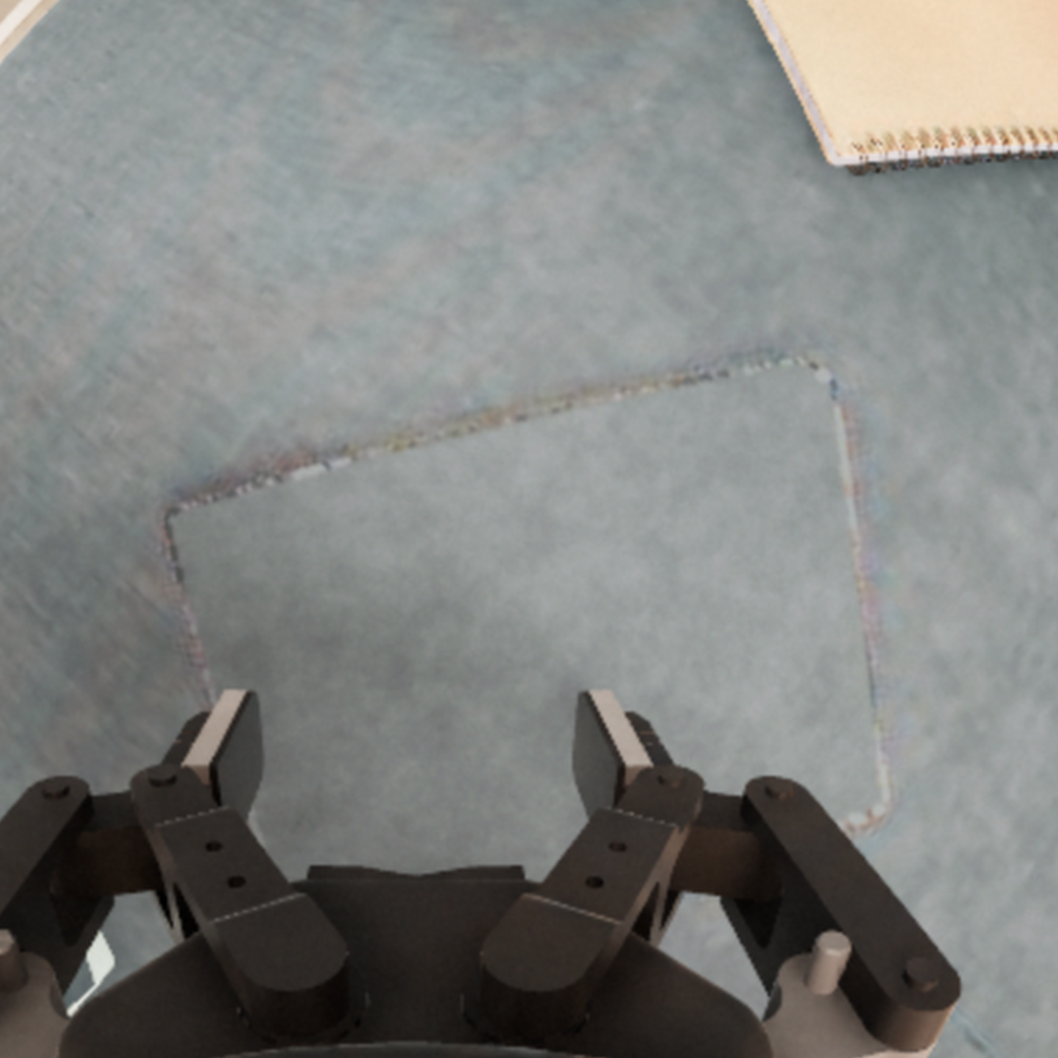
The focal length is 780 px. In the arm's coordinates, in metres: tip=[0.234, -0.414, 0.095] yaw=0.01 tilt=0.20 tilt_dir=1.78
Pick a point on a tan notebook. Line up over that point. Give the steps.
Tan notebook: at (950, 54)
Spot straight below the gripper: (427, 669)
Offset right in the picture ≈ 0.201 m
Offset up in the picture ≈ 0.234 m
Picture right, in the arm's axes = (cos(yaw), sin(yaw)) = (cos(0.01), sin(0.01)) = (1.000, 0.010)
Picture up, in the arm's axes = (-sin(yaw), cos(yaw)) = (-0.010, 1.000)
Move = offset right × picture right + offset up × picture up = 0.201 × (1.000, 0.010) + 0.234 × (-0.010, 1.000) = (0.199, 0.236) m
Goal = tip + move = (0.234, -0.414) + (0.199, 0.236) = (0.433, -0.178) m
Length of the move = √(0.199² + 0.236²) = 0.309 m
Already lined up (within 0.02 m)? 0.309 ≥ 0.02, so no
